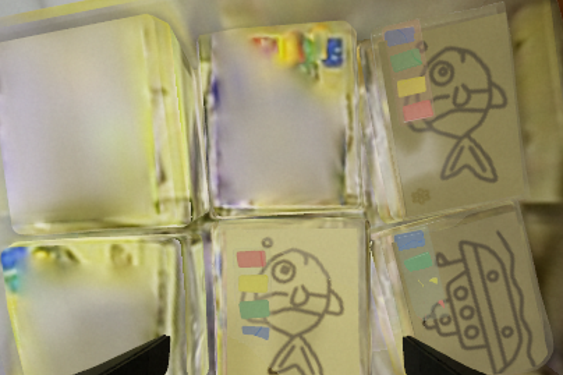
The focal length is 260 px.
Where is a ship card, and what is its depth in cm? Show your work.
Pixel: (470, 315)
Edge pixels: (398, 315), (537, 280)
Span in pixels = sqrt((537 - 398)**2 + (315 - 280)**2) = 143 px
True span ~ 9.2 cm
Depth = focal length * true span / span in pixels = 260 * 9.2 / 143 = 16.7 cm
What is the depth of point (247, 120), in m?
0.175
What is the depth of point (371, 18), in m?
0.182
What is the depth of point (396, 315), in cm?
17.9
